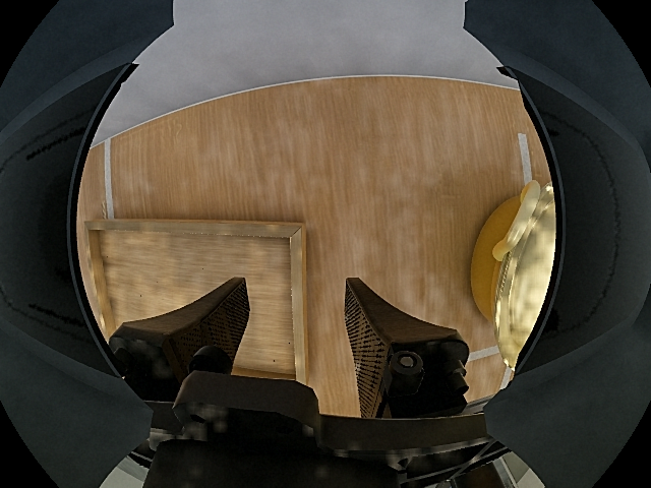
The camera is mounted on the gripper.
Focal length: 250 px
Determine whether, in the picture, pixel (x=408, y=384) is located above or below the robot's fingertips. Below.
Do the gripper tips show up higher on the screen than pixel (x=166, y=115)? No.
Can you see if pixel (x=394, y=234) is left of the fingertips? No.
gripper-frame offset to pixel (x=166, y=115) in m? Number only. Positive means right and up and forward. -0.137, +0.120, +0.116
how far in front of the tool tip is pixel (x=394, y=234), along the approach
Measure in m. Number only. 0.079
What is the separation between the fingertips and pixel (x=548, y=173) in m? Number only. 0.271
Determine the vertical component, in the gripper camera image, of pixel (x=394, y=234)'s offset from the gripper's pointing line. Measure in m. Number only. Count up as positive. +0.005
